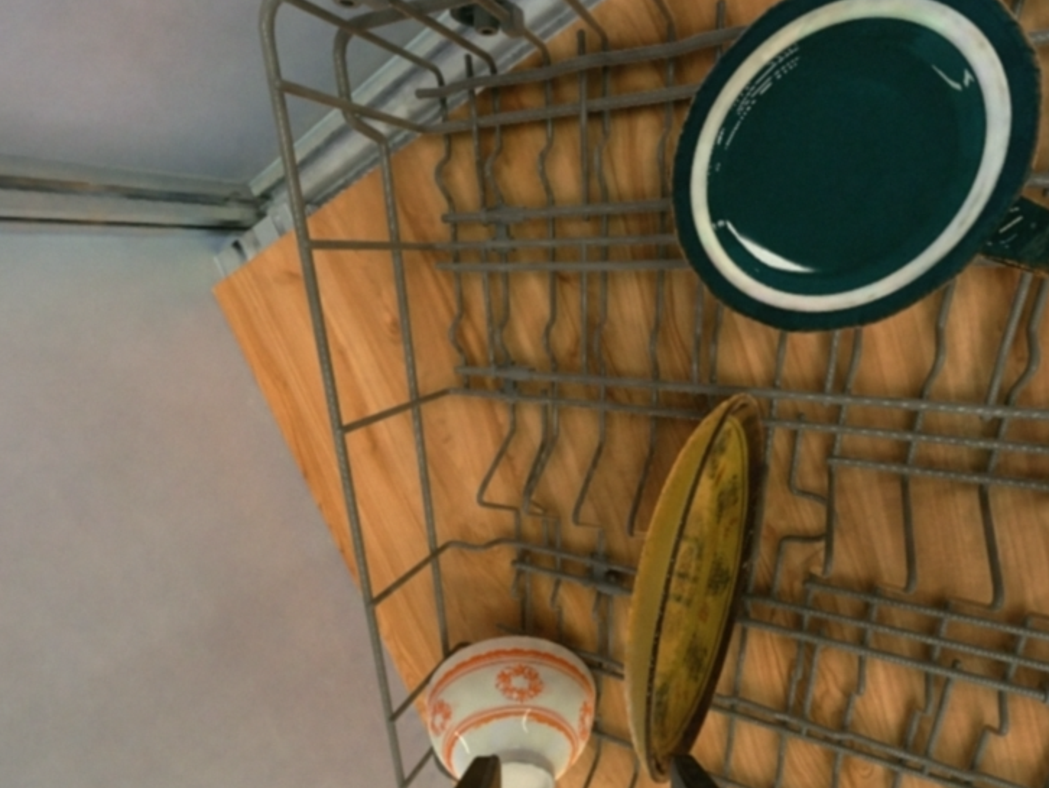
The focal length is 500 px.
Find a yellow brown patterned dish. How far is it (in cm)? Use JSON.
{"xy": [674, 673], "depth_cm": 22.0}
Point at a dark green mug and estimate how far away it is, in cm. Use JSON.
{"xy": [792, 207], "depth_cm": 13.6}
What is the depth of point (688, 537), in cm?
21.1
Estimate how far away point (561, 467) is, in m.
0.309
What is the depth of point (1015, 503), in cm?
22.0
